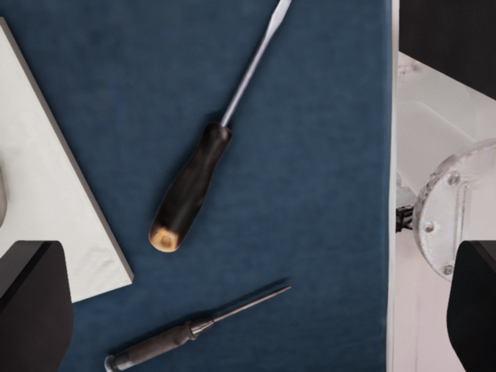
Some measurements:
Input: relative position of the spot at (x=137, y=334) wrt fingertips in gripper coords
Use a full sentence.
Output: Getting the fingertips onto the spot at (x=137, y=334) requires moving 9.6 cm to the left, 23.1 cm down and 28.3 cm forward.
Input: What is the current distance between the fingertips and the spot at (x=169, y=57)? Use a full sentence.
Output: Measured from the fingertips, the spot at (x=169, y=57) is 28.8 cm away.
Input: how far is the spot at (x=34, y=144) in front of gripper along the direction its pointing
Use a full sentence.
Output: Ignoring sideways offset, the spot at (x=34, y=144) is ahead of the fingertips along the gripper's pointing direction by 26.9 cm.
Input: I'm aiming for the spot at (x=34, y=144): left or right from here? Use a full sentence.
Output: For alignment with the spot at (x=34, y=144), the direction of travel is left.
